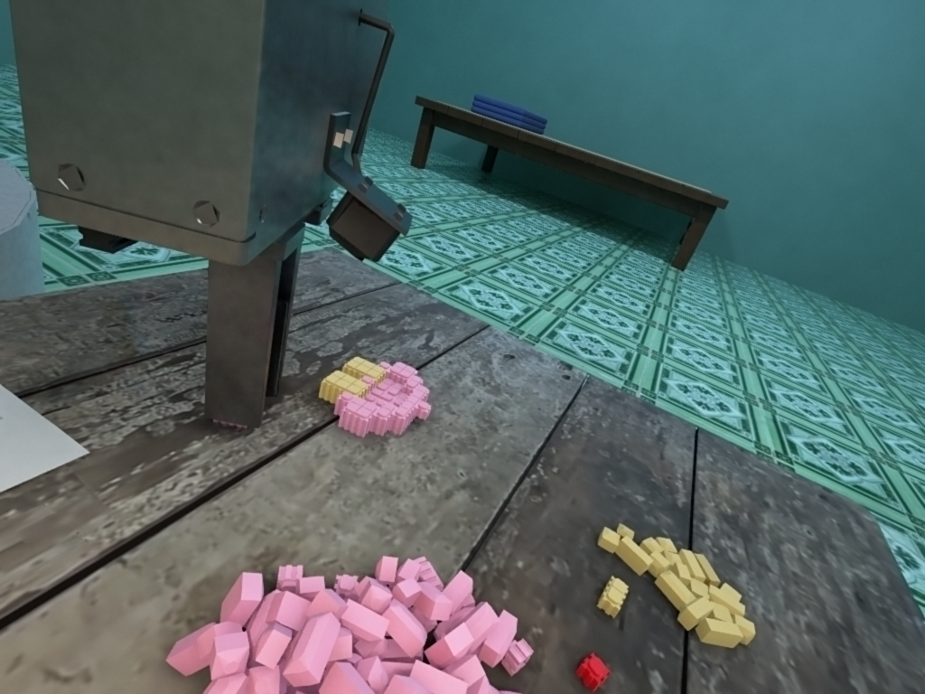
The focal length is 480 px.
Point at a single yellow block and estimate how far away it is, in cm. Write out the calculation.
Position in the image: (615, 587)
Edge pixels: (605, 612), (621, 580)
Span in pixels = √((621 − 605)² + (612 − 580)²) = 36 px
Physical span ≈ 1.5 cm
Depth = focal length × physical span ÷ span in pixels = 480 × 1.5 ÷ 36 = 20.0 cm
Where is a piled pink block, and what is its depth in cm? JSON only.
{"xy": [226, 662], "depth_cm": 11.9}
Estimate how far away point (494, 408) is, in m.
0.306
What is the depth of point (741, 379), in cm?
140.4
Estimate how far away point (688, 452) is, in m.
0.330
